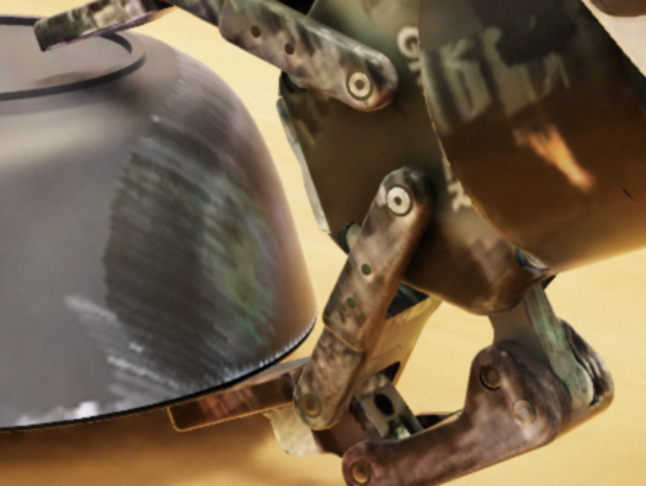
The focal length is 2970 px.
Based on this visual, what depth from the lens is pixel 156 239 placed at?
652 mm

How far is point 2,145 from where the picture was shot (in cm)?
64.4

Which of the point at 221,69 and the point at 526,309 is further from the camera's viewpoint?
the point at 221,69

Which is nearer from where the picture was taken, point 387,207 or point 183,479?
point 387,207

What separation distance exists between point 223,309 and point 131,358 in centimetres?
2.8

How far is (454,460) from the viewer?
62.7 centimetres

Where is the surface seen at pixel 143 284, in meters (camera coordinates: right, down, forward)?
(-0.039, 0.009, 0.649)

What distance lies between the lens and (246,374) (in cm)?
67.3

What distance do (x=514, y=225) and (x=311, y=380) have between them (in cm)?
7.8

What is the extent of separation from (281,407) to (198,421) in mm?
22

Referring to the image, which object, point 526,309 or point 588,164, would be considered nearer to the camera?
point 588,164

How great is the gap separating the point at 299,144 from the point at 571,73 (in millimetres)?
91

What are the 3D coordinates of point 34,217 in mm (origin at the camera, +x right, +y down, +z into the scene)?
(-62, -6, 640)

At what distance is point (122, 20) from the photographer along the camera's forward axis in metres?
0.65

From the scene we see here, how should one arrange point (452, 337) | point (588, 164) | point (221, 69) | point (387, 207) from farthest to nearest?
point (221, 69), point (452, 337), point (387, 207), point (588, 164)

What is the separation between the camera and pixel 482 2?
0.58 meters

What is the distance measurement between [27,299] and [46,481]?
0.153 ft

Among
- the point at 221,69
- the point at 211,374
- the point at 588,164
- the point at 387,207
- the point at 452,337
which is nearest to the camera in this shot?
the point at 588,164

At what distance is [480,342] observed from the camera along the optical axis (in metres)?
0.76

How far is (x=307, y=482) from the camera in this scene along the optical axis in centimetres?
67.1

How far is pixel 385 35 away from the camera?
0.61 meters

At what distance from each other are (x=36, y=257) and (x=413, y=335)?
0.09 metres

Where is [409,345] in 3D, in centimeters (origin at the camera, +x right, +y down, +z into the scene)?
(1.9, 2.3, 65.5)
